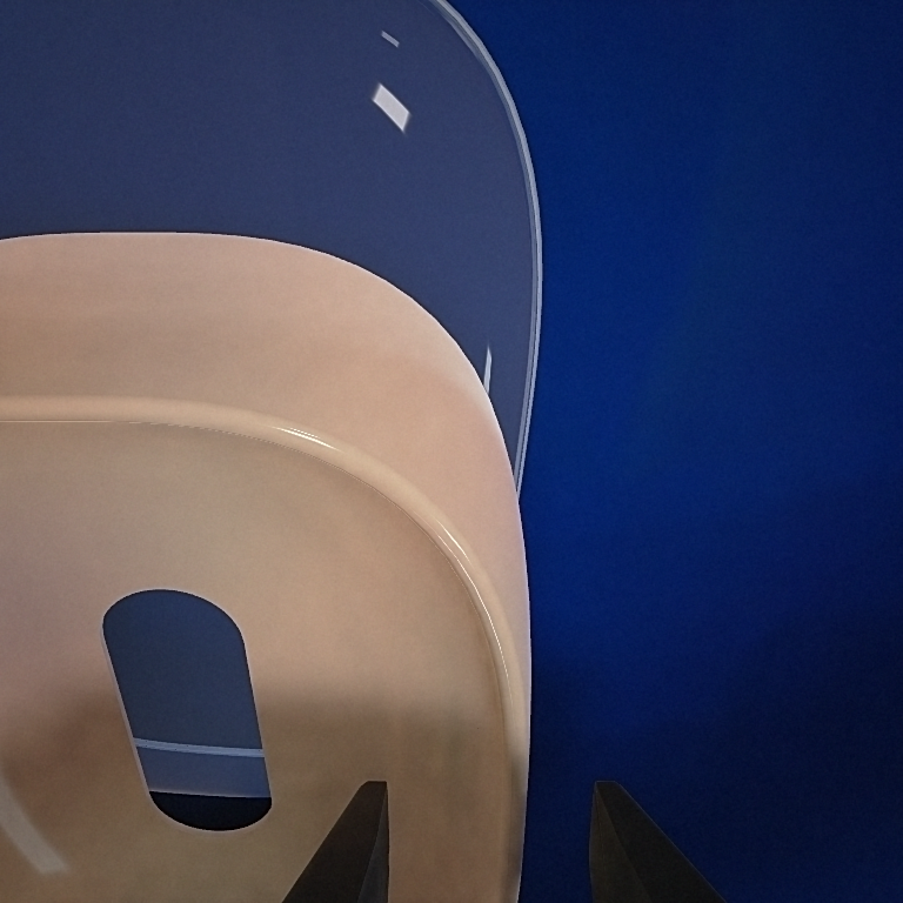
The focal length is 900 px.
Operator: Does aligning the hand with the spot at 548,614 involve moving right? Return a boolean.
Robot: true
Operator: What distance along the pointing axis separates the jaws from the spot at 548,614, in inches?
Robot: Close to 1.5 inches.
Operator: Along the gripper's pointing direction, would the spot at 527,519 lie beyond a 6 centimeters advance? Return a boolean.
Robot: false
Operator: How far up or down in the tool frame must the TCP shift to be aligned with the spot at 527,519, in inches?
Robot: Go 1.0 inches up.
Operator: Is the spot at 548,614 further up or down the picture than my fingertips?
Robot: The spot at 548,614 is further up in the picture.
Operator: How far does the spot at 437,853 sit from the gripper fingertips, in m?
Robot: 0.021 meters, roughly.
